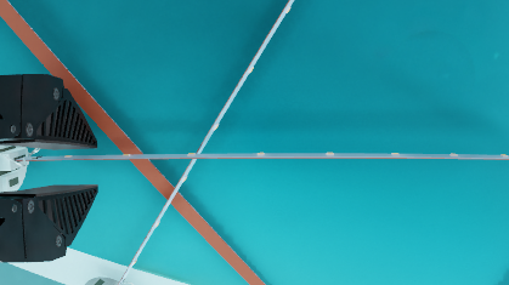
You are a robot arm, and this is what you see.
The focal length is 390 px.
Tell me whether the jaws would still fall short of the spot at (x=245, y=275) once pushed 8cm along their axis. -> no
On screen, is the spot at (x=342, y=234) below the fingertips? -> yes
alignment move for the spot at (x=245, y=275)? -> right 9.4cm, down 7.3cm
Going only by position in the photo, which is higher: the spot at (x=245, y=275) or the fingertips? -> the fingertips
